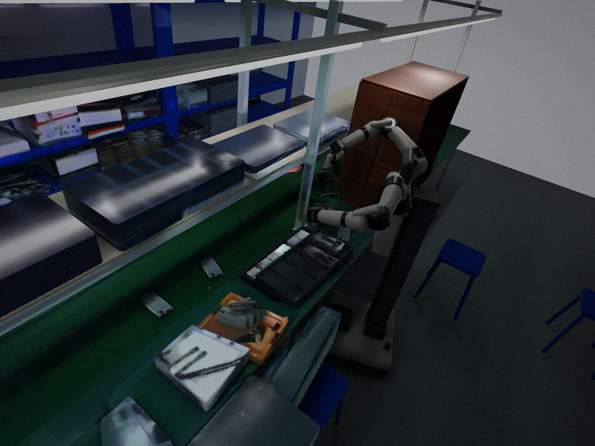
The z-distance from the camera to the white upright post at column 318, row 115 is 1.70 m.
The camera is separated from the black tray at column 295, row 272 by 1.78 m.
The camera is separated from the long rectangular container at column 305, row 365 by 1.50 m.
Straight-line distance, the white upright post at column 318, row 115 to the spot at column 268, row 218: 0.73 m.
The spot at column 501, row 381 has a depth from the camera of 2.34 m.
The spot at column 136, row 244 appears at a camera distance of 1.15 m.
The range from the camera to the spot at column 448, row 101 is 2.54 m.
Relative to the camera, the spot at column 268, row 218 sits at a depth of 2.18 m.
